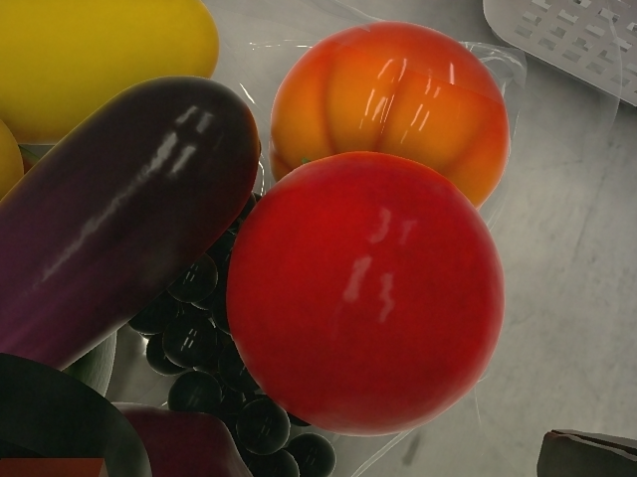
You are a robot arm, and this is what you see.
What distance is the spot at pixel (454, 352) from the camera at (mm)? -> 169
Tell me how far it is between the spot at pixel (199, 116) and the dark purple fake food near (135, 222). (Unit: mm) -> 29
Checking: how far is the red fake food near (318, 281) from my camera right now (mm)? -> 164
